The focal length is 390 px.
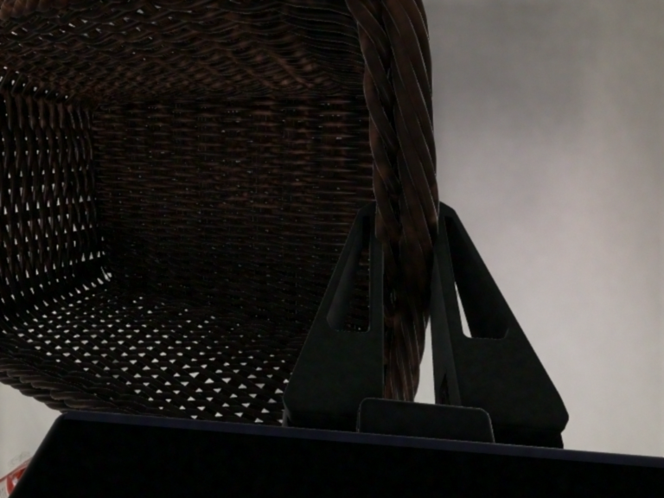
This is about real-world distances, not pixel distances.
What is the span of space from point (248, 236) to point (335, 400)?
182 millimetres

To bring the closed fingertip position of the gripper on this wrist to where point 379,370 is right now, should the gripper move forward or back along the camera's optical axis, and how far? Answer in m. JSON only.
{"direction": "back", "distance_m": 0.052}

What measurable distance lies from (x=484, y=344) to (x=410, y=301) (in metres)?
0.03

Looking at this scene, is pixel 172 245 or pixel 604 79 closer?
pixel 604 79

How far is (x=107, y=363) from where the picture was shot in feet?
0.69

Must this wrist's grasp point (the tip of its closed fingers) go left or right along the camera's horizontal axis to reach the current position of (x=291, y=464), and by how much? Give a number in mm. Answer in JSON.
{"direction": "left", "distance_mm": 27}

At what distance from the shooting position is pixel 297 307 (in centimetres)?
22.9

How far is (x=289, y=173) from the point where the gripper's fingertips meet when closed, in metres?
0.11

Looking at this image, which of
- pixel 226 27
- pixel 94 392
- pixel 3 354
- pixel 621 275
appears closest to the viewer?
pixel 226 27

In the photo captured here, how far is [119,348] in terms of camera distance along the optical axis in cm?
22.0

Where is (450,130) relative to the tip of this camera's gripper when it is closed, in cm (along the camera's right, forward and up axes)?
(3.4, 6.3, 4.6)

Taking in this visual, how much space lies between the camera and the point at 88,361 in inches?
8.47

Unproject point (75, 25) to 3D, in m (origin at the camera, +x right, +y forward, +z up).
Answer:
(-0.111, 0.170, 0.097)

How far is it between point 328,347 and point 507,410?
32mm

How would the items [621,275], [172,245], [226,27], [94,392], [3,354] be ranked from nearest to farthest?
1. [226,27]
2. [621,275]
3. [94,392]
4. [3,354]
5. [172,245]

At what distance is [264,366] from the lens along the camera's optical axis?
0.667 feet

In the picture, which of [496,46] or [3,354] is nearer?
[496,46]

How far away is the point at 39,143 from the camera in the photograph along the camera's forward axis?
0.26 metres

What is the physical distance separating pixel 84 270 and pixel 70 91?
12.5 centimetres

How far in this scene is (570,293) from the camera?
0.577ft

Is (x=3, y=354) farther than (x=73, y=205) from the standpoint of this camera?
No

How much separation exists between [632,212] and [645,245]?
1.5 centimetres

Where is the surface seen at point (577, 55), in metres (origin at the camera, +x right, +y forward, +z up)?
(0.100, 0.159, 0.078)

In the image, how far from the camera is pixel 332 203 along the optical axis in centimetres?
20.6

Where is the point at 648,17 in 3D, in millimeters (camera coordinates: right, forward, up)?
(119, 147, 87)

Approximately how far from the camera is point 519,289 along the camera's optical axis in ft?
0.61

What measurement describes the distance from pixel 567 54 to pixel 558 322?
0.378 ft
